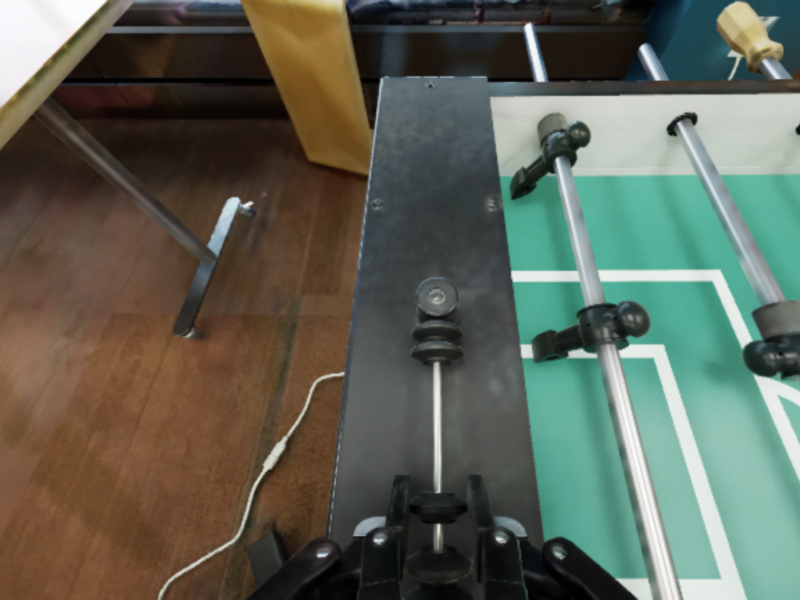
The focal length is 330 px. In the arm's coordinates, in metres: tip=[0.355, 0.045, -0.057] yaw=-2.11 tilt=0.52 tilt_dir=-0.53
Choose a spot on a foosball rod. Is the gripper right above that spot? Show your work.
Foosball rod: pixel (593, 329)
Where the gripper would land: (437, 491)
Error right in the picture ≈ 0.123 m
Error up in the picture ≈ 0.105 m
Picture right, in the arm's axes = (cos(yaw), sin(yaw)) = (cos(-2.11), sin(-2.11)) = (-0.513, -0.858)
Picture up, in the arm's axes = (-sin(yaw), cos(yaw)) = (0.858, -0.513)
Move = error right × picture right + error up × picture up = 0.123 × (-0.513, -0.858) + 0.105 × (0.858, -0.513) = (0.027, -0.159) m
Goal = tip + move = (0.355, 0.045) + (0.027, -0.159) = (0.382, -0.114) m
Length of the move = √(0.027² + (-0.159)²) = 0.161 m
Lined up (within 0.02 m)? 0.161 ≥ 0.02, so no
